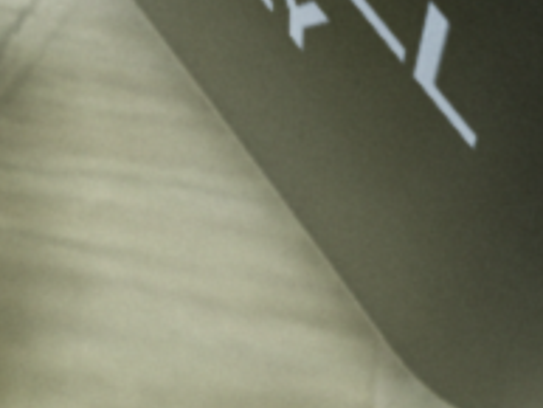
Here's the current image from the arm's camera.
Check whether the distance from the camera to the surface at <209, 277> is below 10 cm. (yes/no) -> no
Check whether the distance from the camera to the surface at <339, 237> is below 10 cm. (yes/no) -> no
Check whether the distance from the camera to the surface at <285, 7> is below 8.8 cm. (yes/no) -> no
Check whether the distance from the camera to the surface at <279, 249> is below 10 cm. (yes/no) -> no
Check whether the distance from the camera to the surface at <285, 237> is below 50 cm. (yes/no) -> yes
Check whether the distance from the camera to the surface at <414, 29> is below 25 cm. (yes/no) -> yes
